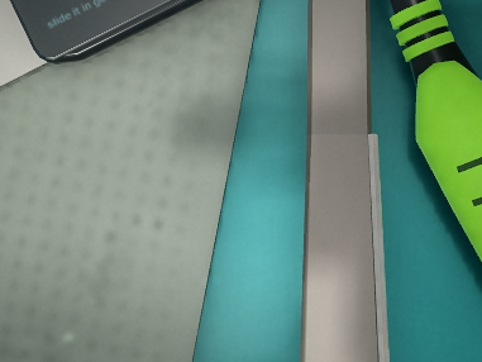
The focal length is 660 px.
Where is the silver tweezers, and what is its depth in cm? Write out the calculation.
Location: (348, 224)
Edge pixels: (304, 184), (380, 184)
Apparent size = 380 - 304 = 76 px
Actual size: about 1.1 cm
Distance = focal length * actual size / apparent size = 660 * 1.1 / 76 = 9.6 cm
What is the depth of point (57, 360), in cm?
12.7
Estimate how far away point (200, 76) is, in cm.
12.7
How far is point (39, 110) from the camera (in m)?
0.127
